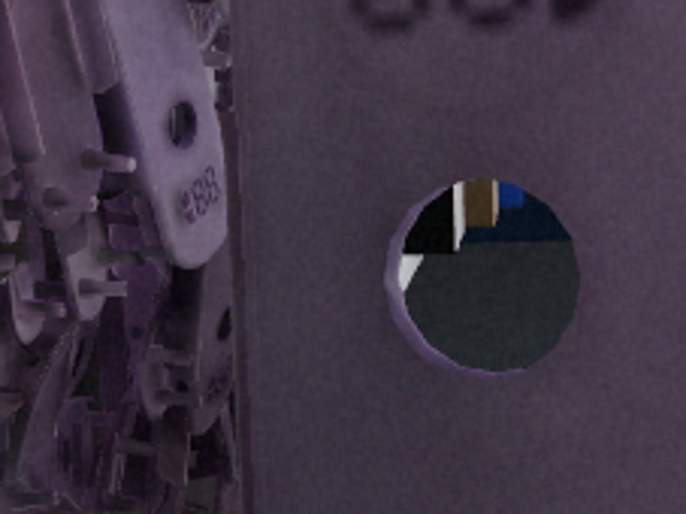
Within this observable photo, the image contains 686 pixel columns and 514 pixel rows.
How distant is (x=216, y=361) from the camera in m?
0.575

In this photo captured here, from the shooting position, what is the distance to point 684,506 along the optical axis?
0.120 metres

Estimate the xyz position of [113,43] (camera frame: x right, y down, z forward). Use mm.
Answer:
(-46, -43, 469)

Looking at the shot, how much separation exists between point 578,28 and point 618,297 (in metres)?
0.014

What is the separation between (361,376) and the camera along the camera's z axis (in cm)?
12.4

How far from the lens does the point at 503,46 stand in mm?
120

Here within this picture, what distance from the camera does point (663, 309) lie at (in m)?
0.119

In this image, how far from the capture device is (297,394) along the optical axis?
0.411 feet

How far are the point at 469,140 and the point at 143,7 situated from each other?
0.360 meters

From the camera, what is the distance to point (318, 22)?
0.405ft

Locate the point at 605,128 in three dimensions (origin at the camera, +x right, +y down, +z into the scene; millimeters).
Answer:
(14, -7, 119)

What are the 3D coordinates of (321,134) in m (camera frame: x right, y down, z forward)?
(-0.001, -0.007, 0.124)

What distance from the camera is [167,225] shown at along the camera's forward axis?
0.491 metres

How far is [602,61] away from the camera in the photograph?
0.119 metres
